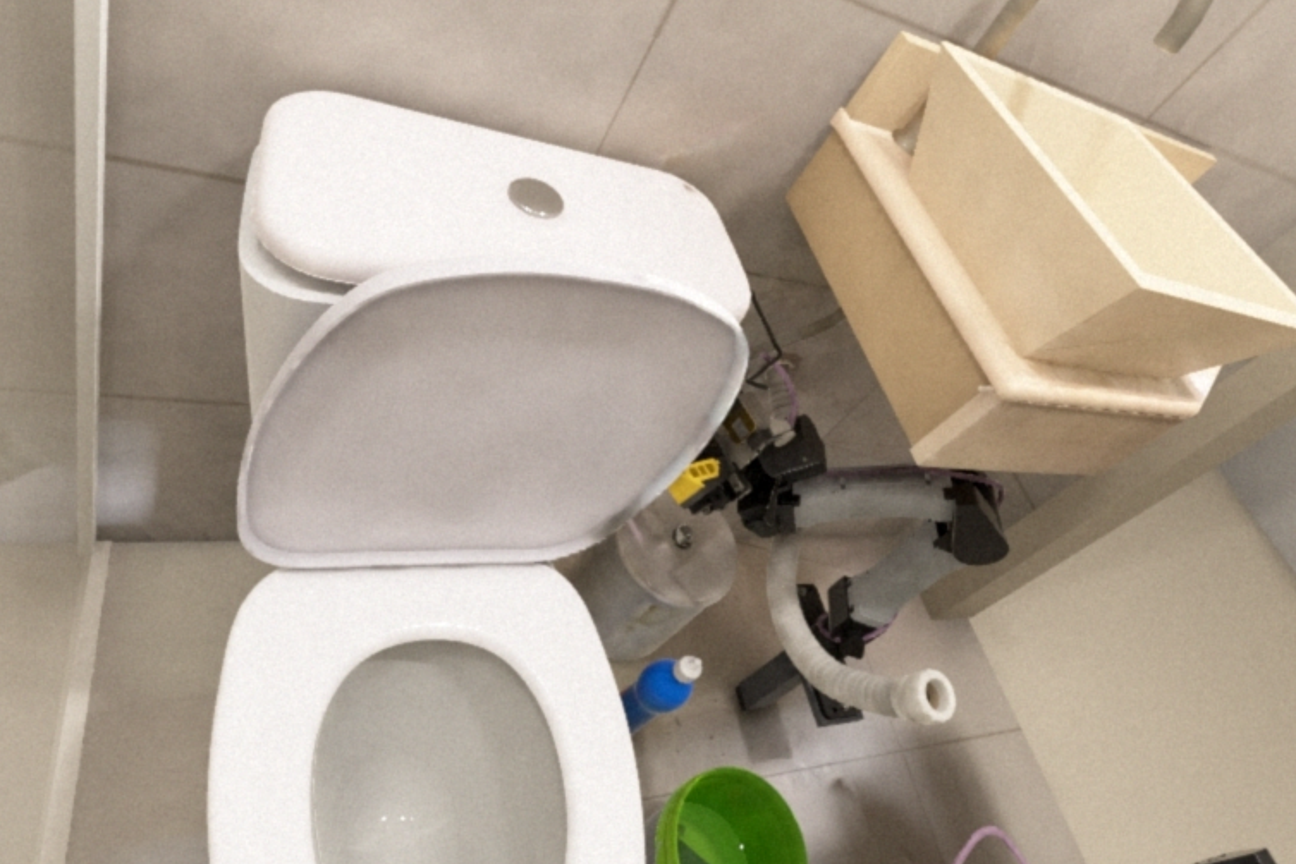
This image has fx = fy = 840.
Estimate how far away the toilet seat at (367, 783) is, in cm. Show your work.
Real size ≈ 36.8 cm
Endpoints: (208, 783), (638, 783)
Size in the image = 638 - 208 = 430 px
Depth = focal length * real size / size in the image = 840 * 36.8 / 430 = 71.9 cm
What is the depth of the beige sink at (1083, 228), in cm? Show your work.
Real size ≈ 39.2 cm
Endpoints: (986, 30), (1179, 422)
Size in the image = sqrt((1179 - 986)^2 + (422 - 30)^2) = 437 px
Depth = focal length * real size / size in the image = 840 * 39.2 / 437 = 75.4 cm
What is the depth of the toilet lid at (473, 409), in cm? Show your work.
Real size ≈ 38.2 cm
Endpoints: (256, 415), (731, 402)
Size in the image = sqrt((731 - 256)^2 + (415 - 402)^2) = 475 px
Depth = focal length * real size / size in the image = 840 * 38.2 / 475 = 67.6 cm
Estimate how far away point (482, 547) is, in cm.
85.4
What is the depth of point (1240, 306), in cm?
61.4
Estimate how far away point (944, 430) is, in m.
0.687
